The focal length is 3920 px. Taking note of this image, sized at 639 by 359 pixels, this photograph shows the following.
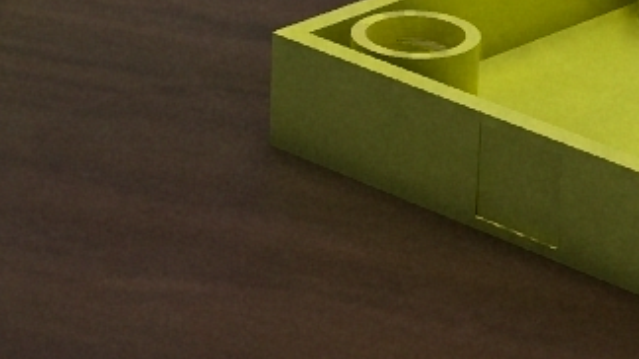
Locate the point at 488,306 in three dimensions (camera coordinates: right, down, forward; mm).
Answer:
(38, 29, 895)

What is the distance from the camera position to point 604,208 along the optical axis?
0.902 metres

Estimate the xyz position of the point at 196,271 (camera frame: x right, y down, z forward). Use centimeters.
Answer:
(-2.9, 2.1, 90.8)

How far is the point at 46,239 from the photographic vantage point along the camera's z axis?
3.024ft

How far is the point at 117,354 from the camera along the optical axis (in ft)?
2.845

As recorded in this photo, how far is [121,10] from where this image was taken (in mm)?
1059

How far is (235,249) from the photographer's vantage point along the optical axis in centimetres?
91.9

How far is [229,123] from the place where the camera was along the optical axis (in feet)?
3.245

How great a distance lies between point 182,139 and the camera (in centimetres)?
97.9

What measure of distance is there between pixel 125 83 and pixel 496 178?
12.8 cm

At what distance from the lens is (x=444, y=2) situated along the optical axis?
100.1 cm
